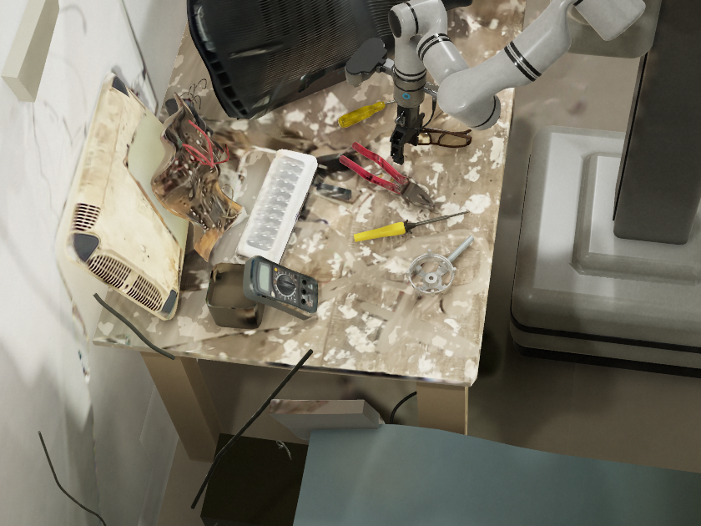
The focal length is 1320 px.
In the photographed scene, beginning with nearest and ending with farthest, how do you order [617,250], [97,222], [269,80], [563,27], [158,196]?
1. [563,27]
2. [97,222]
3. [158,196]
4. [269,80]
5. [617,250]

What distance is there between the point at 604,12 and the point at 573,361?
1242 mm

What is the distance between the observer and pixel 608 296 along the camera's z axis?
111.60 inches

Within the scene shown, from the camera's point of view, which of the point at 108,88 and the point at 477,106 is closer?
the point at 477,106

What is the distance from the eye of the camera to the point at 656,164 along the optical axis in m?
2.605

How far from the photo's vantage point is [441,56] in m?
2.118

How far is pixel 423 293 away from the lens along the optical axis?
2.351 meters

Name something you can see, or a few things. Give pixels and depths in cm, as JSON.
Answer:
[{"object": "cream appliance", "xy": [108, 204], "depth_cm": 223.3}, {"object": "brown eyeglasses", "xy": [459, 140], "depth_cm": 253.0}, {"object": "grey multimeter", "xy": [260, 285], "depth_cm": 228.4}, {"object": "brown circuit board", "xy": [212, 213], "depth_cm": 242.6}, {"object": "red handled pliers", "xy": [405, 192], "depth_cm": 247.4}, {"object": "white led lamp", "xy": [256, 235], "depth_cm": 242.2}]

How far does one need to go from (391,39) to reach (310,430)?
81.3 cm

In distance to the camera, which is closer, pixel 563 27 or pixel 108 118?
pixel 563 27

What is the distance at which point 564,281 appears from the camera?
2.860 meters

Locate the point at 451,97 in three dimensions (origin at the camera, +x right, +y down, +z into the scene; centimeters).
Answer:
(15.7, -25.6, 204.2)

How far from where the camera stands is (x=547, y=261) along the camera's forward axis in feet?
9.476

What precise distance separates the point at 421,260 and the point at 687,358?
2.795 feet

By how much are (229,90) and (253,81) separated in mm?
50

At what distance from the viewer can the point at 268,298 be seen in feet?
7.497

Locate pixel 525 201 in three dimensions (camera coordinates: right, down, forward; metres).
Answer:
(0.399, -0.140, 3.008)

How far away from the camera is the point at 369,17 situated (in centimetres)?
249.8
